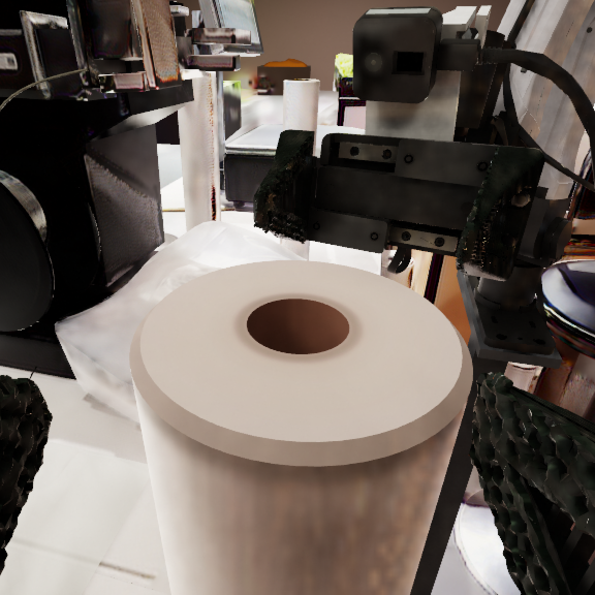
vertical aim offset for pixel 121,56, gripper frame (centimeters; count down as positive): -6.1
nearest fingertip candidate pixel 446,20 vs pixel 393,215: pixel 393,215
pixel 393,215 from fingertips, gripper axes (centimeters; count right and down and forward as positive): 8.0, 2.1, 18.5
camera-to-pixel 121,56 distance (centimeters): 35.3
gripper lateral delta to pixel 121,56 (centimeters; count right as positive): -11.1
